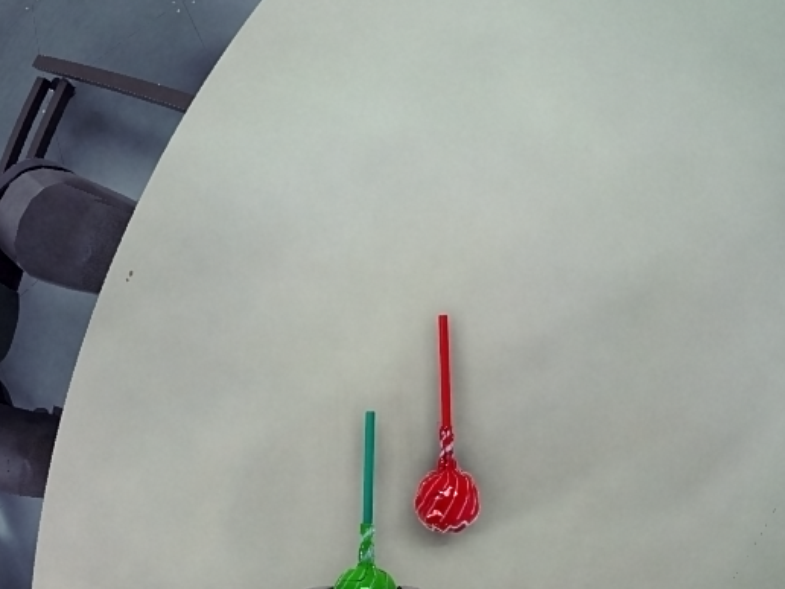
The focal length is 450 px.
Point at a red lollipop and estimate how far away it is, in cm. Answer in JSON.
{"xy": [458, 504], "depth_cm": 15.9}
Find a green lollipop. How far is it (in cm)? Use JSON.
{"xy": [362, 580], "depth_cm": 14.6}
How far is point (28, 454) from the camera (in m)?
0.318
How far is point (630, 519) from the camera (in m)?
0.182
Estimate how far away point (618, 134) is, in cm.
17.7
